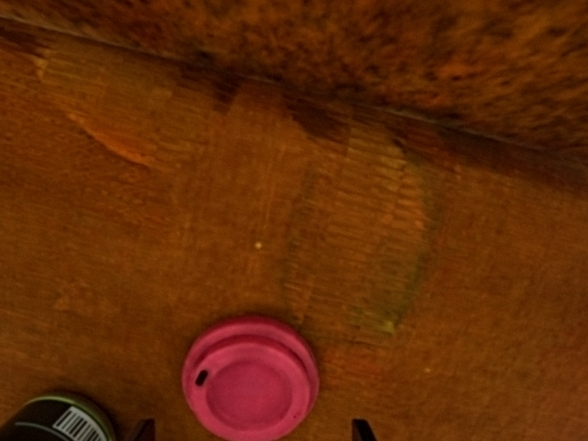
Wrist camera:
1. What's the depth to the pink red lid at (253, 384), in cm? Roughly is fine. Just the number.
16
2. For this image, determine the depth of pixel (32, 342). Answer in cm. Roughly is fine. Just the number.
16
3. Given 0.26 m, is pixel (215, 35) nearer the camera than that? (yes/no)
yes
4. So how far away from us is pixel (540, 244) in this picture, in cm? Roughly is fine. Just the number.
20
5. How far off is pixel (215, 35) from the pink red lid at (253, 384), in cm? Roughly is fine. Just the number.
22
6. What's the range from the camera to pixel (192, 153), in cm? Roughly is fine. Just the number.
16
